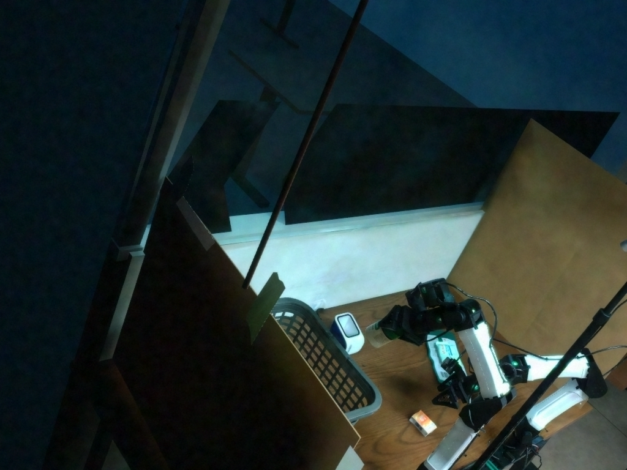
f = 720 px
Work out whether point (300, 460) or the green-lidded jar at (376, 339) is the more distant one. the green-lidded jar at (376, 339)
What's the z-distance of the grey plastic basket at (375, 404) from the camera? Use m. 1.85 m
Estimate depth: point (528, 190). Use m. 2.79 m
